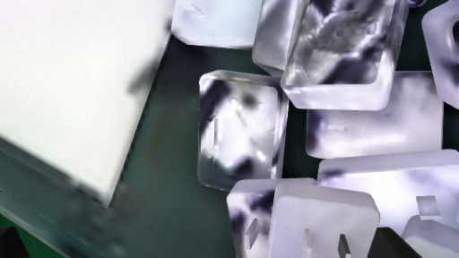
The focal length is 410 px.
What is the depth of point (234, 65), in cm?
20.9
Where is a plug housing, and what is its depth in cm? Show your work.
Position in the image: (250, 135)
Edge pixels: (198, 130), (285, 131)
Size in the image = √((285 − 198)² + (131 − 130)²) = 87 px
True size ≈ 3.9 cm
Distance = focal length × true size / size in the image = 410 × 3.9 / 87 = 18.4 cm
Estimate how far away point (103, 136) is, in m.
0.232
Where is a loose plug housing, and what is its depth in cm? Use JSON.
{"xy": [335, 55], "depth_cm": 16.9}
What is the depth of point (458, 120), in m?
0.171
